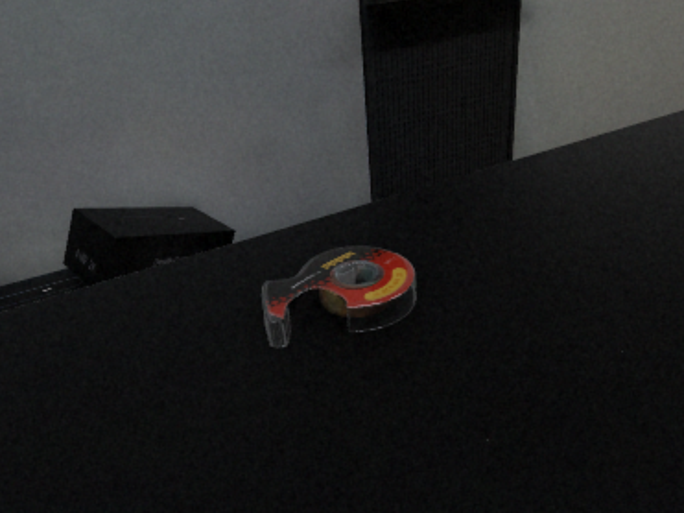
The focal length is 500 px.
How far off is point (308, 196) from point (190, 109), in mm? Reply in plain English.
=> Between point (190, 109) and point (308, 196), the distance is 252 mm.
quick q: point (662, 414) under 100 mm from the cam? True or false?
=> False
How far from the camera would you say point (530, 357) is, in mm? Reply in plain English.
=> The camera is separated from point (530, 357) by 243 mm.
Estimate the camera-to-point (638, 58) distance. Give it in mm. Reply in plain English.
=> Point (638, 58) has a depth from the camera of 1074 mm.
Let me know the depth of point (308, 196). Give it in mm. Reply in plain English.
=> The camera sees point (308, 196) at a depth of 853 mm.
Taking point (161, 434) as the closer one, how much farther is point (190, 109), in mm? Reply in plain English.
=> Along the optical axis, point (190, 109) is offset behind point (161, 434) by 490 mm.
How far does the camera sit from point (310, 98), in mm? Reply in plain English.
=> The camera sees point (310, 98) at a depth of 782 mm.
